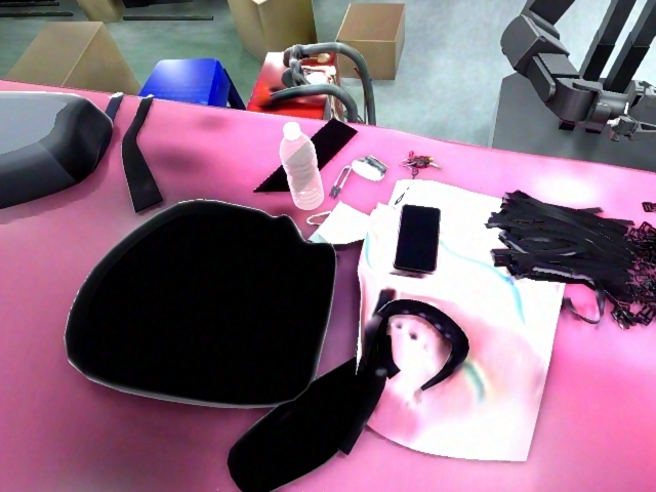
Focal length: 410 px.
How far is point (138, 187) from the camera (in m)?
1.012
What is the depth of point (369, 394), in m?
0.675
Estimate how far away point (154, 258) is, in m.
0.803
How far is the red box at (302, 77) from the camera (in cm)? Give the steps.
Actual size ≈ 40.6 cm
Edges: (259, 73), (371, 85)
Apparent size = √((371 - 259)² + (85 - 73)²) = 113 px
Distance = focal length · actual size / apparent size = 410 · 40.6 / 113 = 147.3 cm
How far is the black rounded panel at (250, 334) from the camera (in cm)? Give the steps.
Actual size ≈ 58.5 cm
Edges: (121, 239), (368, 420)
Apparent size = √((368 - 121)² + (420 - 239)²) = 306 px
Distance = focal length · actual size / apparent size = 410 · 58.5 / 306 = 78.4 cm
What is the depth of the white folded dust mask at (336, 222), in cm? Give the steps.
Actual size ≈ 12.1 cm
Edges: (311, 224), (367, 221)
Apparent size = √((367 - 311)² + (224 - 221)²) = 56 px
Distance = focal length · actual size / apparent size = 410 · 12.1 / 56 = 88.6 cm
